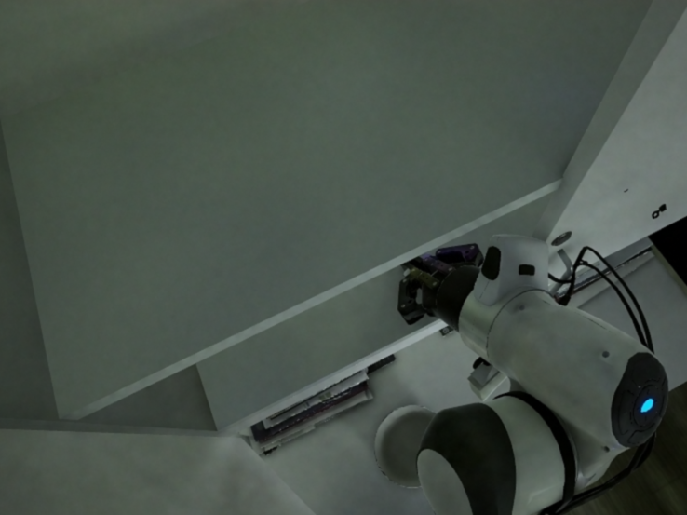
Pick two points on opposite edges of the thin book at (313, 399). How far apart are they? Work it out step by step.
Actual size ≈ 26.3 cm
Opposite edges: (264, 424), (366, 373)
Size in the image = √((366 - 264)² + (424 - 373)²) = 114 px
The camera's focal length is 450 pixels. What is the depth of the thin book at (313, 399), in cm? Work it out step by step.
Distance from the camera = focal length × actual size / size in the image = 450 × 26.3 / 114 = 103.8 cm
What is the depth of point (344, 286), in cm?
36.4
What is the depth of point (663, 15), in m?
0.231
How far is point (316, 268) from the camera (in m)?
0.362
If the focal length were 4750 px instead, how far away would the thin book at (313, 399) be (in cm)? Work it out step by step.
Distance from the camera = focal length × actual size / size in the image = 4750 × 26.3 / 114 = 1095.8 cm
